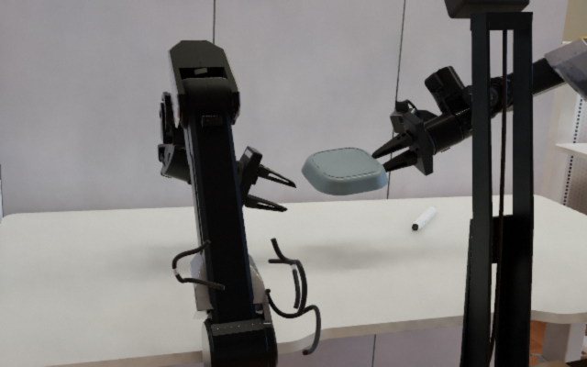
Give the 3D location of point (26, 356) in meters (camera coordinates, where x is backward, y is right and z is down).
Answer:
(-0.778, -0.307, 0.198)

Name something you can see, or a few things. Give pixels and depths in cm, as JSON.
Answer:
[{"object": "grey blue tray", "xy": [343, 173], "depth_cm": 108.6}]

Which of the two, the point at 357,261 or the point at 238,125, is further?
the point at 238,125

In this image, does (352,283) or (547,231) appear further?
(547,231)

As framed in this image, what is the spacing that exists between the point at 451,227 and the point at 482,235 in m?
0.536

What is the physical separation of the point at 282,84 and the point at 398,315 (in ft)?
2.013

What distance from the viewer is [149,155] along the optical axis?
1.341 meters

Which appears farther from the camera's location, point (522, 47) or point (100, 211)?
point (100, 211)

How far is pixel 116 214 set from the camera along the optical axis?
4.300 ft

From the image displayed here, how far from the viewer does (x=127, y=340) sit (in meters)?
0.825

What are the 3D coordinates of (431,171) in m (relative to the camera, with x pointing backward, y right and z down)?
(-1.167, 0.238, -0.021)

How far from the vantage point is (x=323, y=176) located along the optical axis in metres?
1.080

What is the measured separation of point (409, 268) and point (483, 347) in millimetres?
295

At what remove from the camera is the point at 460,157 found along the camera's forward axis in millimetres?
1550

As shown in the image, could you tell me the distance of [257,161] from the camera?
1.056 m

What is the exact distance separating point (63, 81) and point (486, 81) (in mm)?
813

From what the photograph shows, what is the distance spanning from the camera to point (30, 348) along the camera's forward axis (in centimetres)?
79.7

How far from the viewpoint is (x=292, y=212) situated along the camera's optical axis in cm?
138.0
